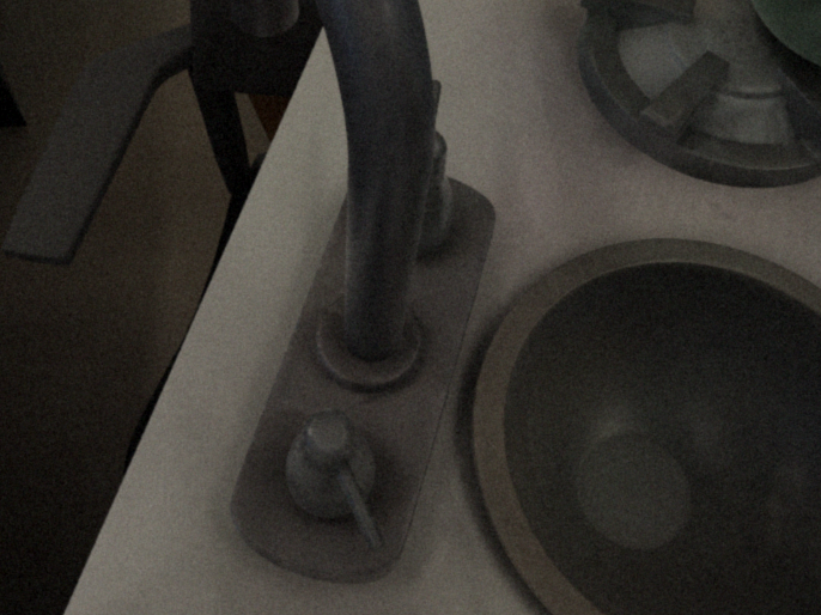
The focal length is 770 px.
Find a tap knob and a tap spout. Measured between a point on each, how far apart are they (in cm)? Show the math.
Tap knob: at (338, 485), depth ≈ 21.7 cm
Tap spout: at (262, 4), depth ≈ 21.6 cm
Difference in the image plane ≈ 13.6 cm
Depth difference = 21.7 − 21.6 = 0.1 cm
Distance = √(difference in the image plane² + depth difference²) = √(13.6² + 0.1²) = 13.6 cm
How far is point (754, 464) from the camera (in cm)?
32.1
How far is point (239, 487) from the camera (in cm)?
24.6
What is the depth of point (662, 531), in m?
0.32
